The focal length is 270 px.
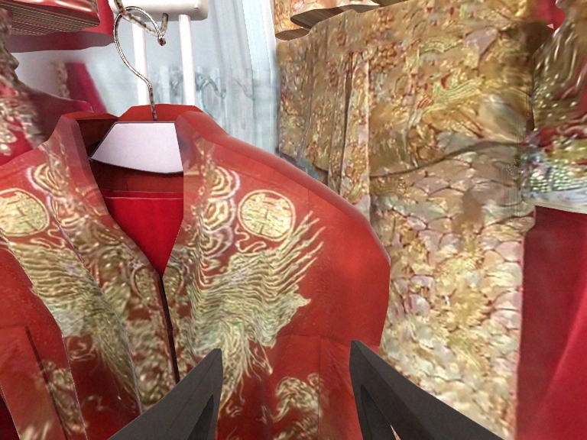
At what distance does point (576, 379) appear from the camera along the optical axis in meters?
0.32

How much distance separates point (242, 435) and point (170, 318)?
16.7cm

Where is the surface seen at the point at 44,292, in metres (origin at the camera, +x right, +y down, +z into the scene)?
(-0.230, 0.068, 0.253)

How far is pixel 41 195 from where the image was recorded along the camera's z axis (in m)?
0.23

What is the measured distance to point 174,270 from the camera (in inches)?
9.85

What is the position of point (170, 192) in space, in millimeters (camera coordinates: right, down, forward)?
(-123, -27, 272)

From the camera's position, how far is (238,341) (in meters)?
0.28

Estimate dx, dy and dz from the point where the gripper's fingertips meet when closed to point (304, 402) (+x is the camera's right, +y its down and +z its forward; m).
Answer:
(0.015, 0.142, 0.188)

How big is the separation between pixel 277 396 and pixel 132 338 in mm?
155

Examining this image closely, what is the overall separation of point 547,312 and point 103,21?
0.71 m

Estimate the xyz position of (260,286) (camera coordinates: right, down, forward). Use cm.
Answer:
(-3.0, 6.0, 24.6)

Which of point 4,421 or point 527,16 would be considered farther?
point 4,421

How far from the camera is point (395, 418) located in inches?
2.61

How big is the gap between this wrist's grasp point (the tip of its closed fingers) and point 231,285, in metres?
0.16

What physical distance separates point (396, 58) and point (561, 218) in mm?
268

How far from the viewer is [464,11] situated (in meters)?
0.25

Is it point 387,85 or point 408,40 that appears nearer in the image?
point 408,40

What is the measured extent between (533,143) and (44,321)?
58.9 cm

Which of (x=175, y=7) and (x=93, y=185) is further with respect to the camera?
(x=175, y=7)

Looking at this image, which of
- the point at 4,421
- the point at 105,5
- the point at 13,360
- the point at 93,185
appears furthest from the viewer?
the point at 105,5

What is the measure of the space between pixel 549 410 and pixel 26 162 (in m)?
0.60

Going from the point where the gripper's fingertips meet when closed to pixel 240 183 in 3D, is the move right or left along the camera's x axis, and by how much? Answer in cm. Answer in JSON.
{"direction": "left", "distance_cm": 3.9}

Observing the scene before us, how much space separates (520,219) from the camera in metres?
0.37

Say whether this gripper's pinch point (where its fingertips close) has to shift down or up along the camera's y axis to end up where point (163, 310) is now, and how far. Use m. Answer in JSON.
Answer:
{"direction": "down", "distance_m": 0.036}

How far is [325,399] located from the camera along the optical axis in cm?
28.6

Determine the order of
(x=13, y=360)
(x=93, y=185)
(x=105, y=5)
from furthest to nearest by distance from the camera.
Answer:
(x=105, y=5) → (x=13, y=360) → (x=93, y=185)

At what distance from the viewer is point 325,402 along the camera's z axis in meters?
0.29
